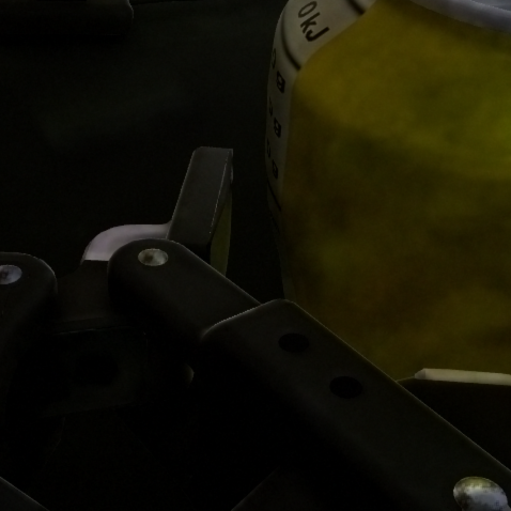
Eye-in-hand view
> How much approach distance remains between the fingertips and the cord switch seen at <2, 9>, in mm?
146 mm
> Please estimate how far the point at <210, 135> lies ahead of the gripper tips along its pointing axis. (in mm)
114 mm
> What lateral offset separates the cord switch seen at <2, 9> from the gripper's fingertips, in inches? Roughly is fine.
6 in to the left
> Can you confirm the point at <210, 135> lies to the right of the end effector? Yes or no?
no
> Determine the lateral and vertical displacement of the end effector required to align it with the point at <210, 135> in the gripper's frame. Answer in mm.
66 mm to the left, 40 mm down
